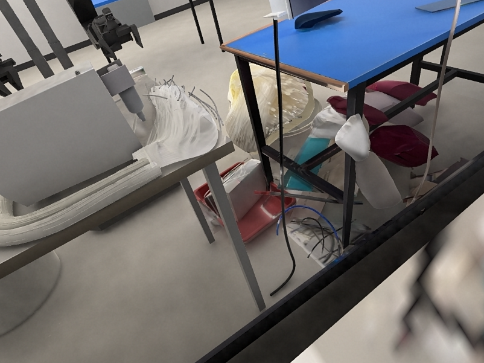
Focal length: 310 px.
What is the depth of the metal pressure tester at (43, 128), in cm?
56.0
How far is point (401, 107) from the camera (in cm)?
147.1
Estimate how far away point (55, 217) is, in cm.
54.2
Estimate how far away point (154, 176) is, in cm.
60.0
